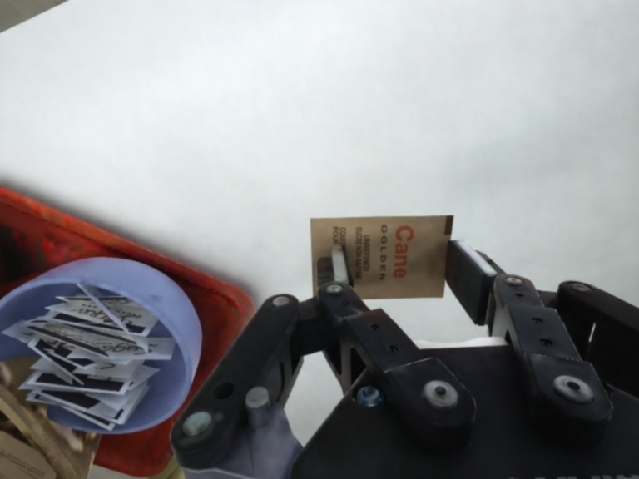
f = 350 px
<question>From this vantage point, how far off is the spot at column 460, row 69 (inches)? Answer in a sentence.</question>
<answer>The spot at column 460, row 69 has a depth from the camera of 10.0 in.</answer>
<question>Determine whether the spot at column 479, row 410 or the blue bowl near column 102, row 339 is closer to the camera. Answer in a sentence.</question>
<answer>Depth-wise, of the spot at column 479, row 410 and the blue bowl near column 102, row 339, the nearer is the spot at column 479, row 410.</answer>
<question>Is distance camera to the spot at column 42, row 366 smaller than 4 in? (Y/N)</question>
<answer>N</answer>
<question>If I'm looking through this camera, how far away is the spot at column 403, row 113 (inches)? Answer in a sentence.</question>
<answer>The image puts the spot at column 403, row 113 at a depth of 10.5 in.</answer>
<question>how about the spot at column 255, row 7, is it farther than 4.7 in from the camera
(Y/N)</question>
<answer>Y</answer>
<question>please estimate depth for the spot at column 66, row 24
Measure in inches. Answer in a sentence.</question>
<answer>The camera sees the spot at column 66, row 24 at a depth of 9.5 in.</answer>
